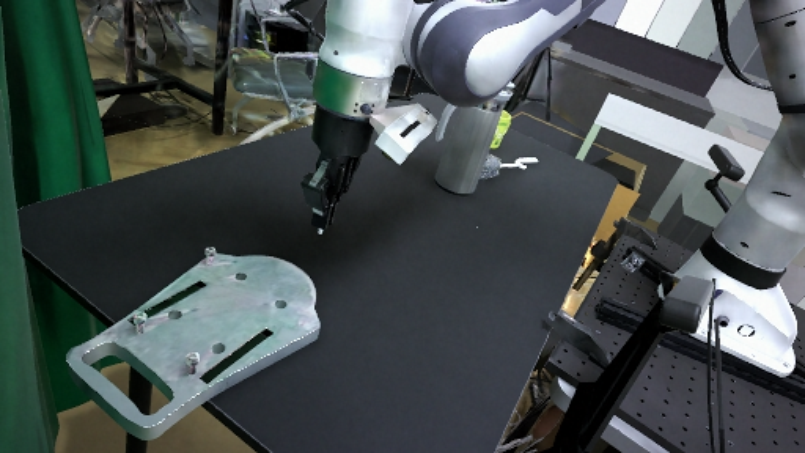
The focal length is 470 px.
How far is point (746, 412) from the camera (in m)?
0.705
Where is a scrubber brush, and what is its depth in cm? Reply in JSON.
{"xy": [489, 162], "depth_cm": 111.9}
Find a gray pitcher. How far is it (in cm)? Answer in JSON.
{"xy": [463, 164], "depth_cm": 99.3}
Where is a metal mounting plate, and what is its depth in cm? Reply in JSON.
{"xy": [191, 312], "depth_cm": 55.1}
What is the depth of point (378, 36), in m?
0.488
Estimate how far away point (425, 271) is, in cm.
77.6
